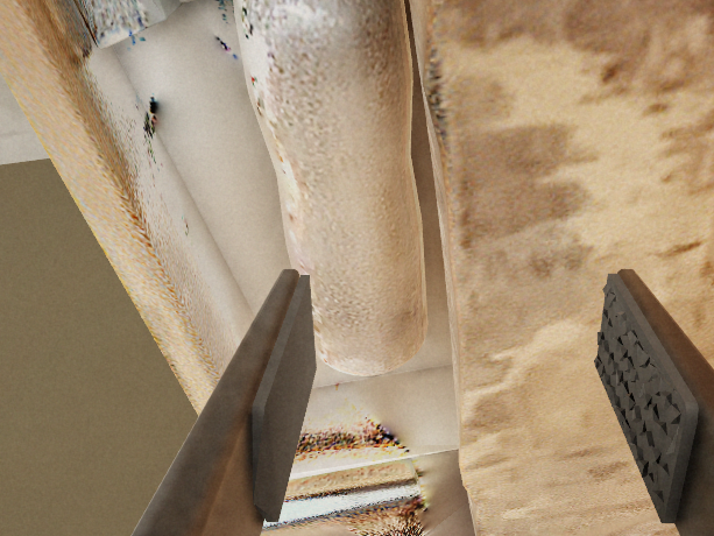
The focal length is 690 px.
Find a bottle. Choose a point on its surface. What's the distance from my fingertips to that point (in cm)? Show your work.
Where the fingertips would meet: at (456, 321), depth ≈ 15.7 cm
Bottle: at (332, 93), depth ≈ 21.5 cm
Ahead = object depth - fingertip depth = 21.5 - 15.7 = 5.8 cm
Right of the fingertips ≈ -3.6 cm
Down from the fingertips ≈ -6.7 cm
Distance = sqrt(ahead^2 + right^2 + down^2) = sqrt(5.8^2 + (-3.6)^2 + (-6.7)^2) = 9.6 cm
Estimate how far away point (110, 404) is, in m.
0.797
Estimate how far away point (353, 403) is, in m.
0.402
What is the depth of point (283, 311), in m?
0.135
